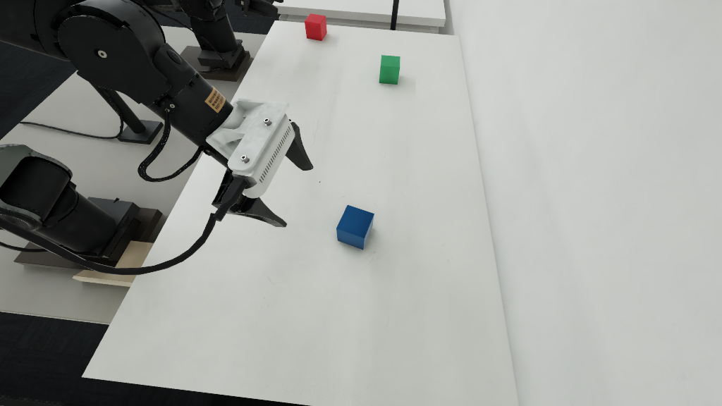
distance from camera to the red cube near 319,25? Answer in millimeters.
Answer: 816 millimetres
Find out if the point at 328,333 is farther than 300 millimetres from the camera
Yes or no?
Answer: Yes
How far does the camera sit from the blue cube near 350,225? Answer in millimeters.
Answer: 463 millimetres
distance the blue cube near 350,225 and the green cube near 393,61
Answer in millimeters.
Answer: 488 millimetres
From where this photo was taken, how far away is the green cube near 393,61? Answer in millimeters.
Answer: 719 millimetres
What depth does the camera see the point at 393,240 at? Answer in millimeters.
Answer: 505 millimetres
